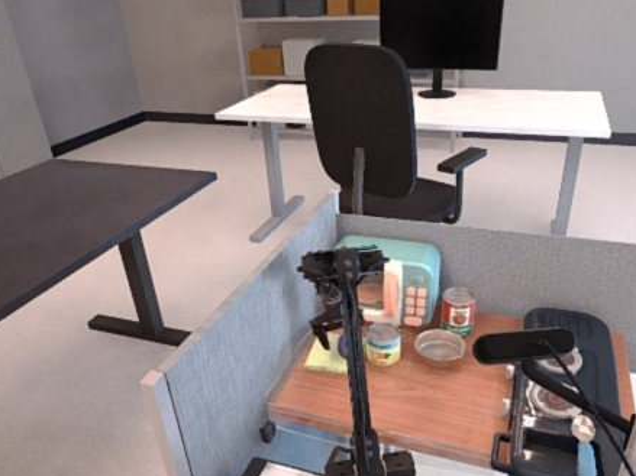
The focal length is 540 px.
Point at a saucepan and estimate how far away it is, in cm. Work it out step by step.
Pixel: (445, 356)
Opposite edges: (415, 350), (464, 350)
Size in pixels = 464 − 415 = 49 px
True size ≈ 9.4 cm
Depth = focal length × true size / size in pixels = 540 × 9.4 / 49 = 103.6 cm
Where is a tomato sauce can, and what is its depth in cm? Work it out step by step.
Pixel: (459, 308)
Opposite edges: (442, 311), (473, 313)
Size in pixels = √((473 − 442)² + (313 − 311)²) = 31 px
True size ≈ 6.1 cm
Depth = focal length × true size / size in pixels = 540 × 6.1 / 31 = 106.3 cm
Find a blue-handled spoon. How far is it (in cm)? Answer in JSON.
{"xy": [584, 430], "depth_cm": 80.9}
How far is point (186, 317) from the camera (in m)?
2.43
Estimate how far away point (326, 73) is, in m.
1.93
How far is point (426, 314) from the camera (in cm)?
110.5
